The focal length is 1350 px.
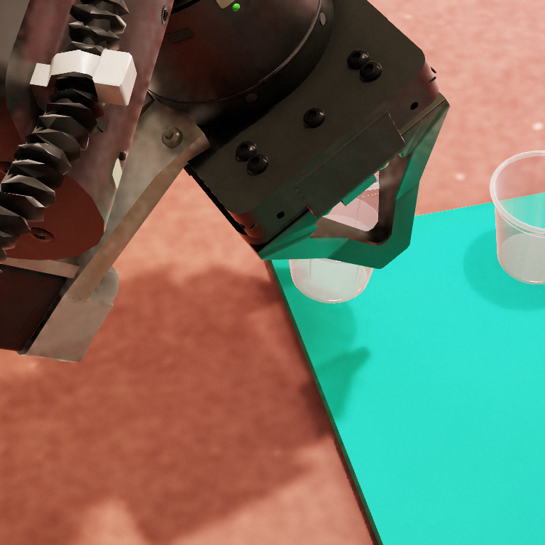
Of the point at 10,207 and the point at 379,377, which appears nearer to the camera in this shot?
the point at 10,207

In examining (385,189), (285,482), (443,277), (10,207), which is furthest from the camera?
(443,277)

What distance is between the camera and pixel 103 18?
238 millimetres

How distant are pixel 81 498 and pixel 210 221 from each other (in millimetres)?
131

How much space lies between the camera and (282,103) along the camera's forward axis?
1.169 feet

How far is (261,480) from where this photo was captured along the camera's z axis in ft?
1.461

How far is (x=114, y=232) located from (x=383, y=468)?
0.131 m

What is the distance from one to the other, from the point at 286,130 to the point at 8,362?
174mm

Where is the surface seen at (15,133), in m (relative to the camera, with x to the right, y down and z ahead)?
(-0.046, -0.025, 0.242)

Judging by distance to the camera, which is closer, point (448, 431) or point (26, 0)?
point (26, 0)

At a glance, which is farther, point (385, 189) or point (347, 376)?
point (347, 376)

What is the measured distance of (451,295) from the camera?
490 mm

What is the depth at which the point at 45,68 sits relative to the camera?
244 millimetres

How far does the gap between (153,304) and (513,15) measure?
229 millimetres

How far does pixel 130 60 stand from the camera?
23.4 cm

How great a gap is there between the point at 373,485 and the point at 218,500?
5.1 cm

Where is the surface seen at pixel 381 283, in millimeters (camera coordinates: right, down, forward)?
(40, 4, 494)

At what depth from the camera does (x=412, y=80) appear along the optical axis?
34.4 cm

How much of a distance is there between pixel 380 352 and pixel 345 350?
0.49 inches

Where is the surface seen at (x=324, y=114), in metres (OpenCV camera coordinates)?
(0.014, -0.041, 0.348)

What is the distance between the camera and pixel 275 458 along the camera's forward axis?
45.1 centimetres

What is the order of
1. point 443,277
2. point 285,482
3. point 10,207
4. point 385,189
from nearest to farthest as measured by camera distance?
point 10,207 < point 385,189 < point 285,482 < point 443,277

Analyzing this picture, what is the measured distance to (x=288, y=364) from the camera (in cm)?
47.7
